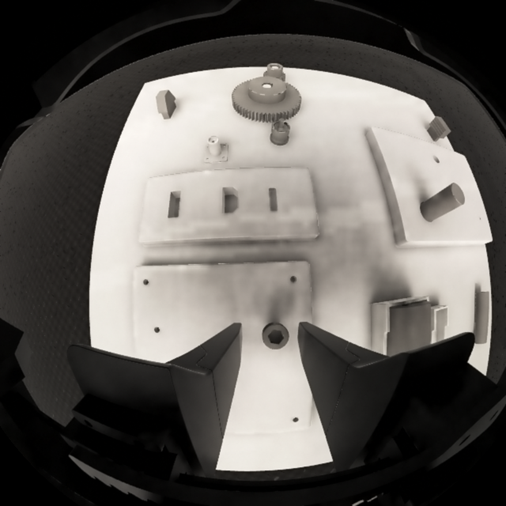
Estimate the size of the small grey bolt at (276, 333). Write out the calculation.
Physical span: about 1.3 cm
Edge pixels: (265, 345), (284, 326)
Span in the image = sqrt((284 - 265)^2 + (345 - 326)^2) = 27 px
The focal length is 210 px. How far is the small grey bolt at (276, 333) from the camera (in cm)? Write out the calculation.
Depth = focal length * physical span / span in the image = 210 * 1.3 / 27 = 10.1 cm
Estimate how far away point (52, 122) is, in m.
0.184
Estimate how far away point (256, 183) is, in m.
0.132
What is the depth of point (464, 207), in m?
0.125
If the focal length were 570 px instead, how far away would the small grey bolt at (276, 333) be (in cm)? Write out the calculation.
Depth = focal length * physical span / span in the image = 570 * 1.3 / 27 = 27.4 cm
